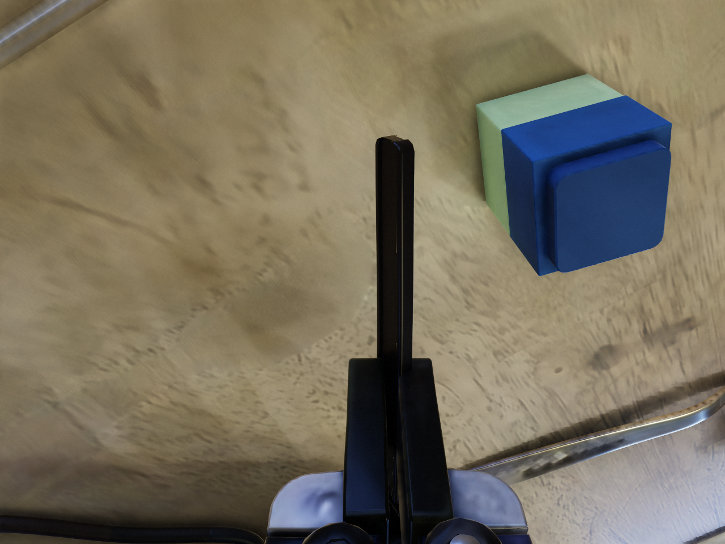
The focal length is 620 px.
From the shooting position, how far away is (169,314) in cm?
18.4

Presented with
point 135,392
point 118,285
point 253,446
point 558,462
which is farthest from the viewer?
point 558,462

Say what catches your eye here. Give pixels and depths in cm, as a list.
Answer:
- black power cord [47, 530]: 21.7 cm
- blue block [618, 151]: 13.5 cm

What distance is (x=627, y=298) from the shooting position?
216mm

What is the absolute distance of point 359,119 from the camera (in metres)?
0.16

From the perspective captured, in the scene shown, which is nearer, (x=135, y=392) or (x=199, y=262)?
(x=199, y=262)

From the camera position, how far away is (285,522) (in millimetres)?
97

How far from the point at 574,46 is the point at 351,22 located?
60mm

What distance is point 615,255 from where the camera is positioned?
147 millimetres

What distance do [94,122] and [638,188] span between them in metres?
0.13

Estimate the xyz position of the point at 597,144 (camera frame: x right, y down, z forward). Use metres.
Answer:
(0.051, -0.028, 0.134)

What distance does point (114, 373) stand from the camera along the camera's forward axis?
19.2cm

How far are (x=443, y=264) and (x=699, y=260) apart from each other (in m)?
0.09

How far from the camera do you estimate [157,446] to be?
0.21m

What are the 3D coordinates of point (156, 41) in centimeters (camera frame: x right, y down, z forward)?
(-4.8, -5.3, 14.2)

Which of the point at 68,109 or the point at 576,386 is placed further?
the point at 576,386

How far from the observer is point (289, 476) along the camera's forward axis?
23.5 cm
